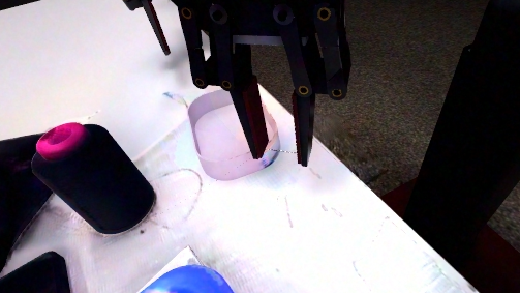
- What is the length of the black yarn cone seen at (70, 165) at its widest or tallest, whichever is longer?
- Roughly 4 in
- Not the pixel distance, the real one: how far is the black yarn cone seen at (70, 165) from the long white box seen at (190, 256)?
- Roughly 5 in
